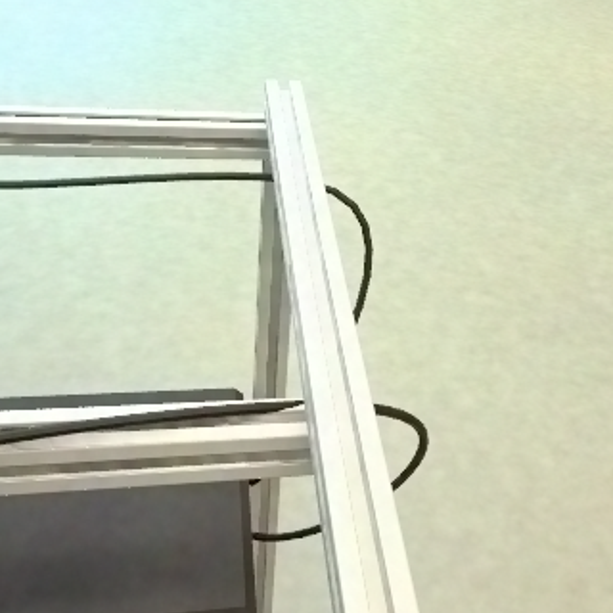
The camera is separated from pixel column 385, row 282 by 1.5 m.
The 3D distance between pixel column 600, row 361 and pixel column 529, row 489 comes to 0.3 m.
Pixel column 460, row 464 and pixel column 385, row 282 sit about 0.4 m from each other.
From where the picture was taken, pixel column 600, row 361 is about 1.3 m away.
